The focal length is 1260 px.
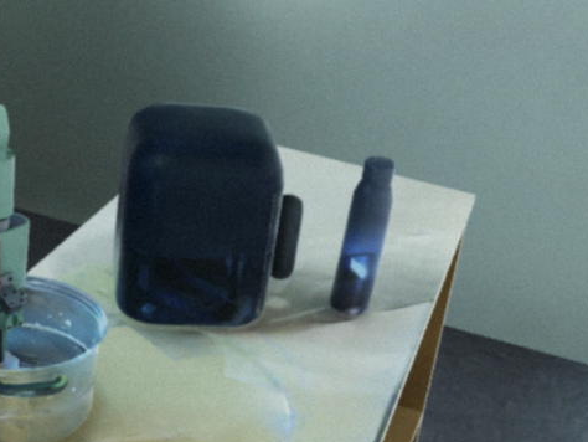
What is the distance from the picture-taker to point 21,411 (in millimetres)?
1642

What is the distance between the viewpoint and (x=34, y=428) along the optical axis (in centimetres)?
166.3

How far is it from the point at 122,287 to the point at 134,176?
0.639 feet

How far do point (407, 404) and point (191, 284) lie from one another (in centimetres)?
105.9

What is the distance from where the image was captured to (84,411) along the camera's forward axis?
1735 mm

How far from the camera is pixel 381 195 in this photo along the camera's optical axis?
6.748ft

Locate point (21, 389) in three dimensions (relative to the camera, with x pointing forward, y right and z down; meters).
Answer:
(1.563, -0.341, 0.211)

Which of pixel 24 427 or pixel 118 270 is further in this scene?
pixel 118 270

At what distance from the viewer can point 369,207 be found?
2.060 meters

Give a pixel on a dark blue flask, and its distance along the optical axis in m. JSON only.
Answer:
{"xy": [360, 291], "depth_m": 2.126}

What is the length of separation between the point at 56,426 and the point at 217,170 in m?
0.473

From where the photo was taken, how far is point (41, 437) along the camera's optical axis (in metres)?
1.676

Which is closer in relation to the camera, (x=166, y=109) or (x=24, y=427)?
(x=24, y=427)

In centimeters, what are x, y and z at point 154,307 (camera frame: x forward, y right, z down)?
(199.9, -22.3, 13.8)

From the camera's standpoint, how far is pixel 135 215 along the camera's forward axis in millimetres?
1947

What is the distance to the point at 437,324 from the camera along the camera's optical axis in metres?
2.809

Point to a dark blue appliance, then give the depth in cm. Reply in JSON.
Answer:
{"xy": [235, 235], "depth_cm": 196.8}

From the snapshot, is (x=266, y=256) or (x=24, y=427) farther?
(x=266, y=256)

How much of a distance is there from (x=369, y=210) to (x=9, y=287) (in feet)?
2.163
